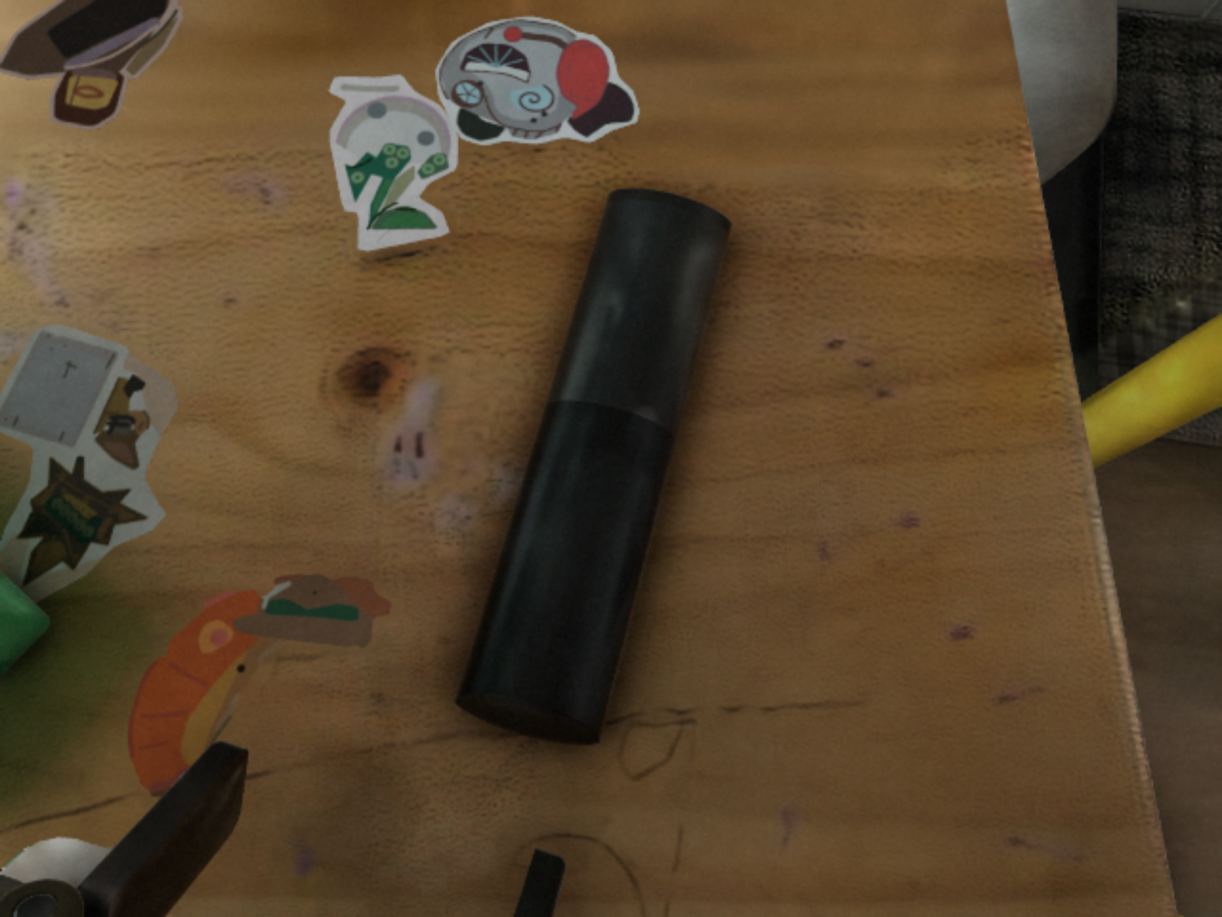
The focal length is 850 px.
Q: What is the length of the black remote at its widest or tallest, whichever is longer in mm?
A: 151 millimetres.
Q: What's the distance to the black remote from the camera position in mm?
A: 234 millimetres.
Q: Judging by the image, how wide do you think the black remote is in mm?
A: 37 millimetres.
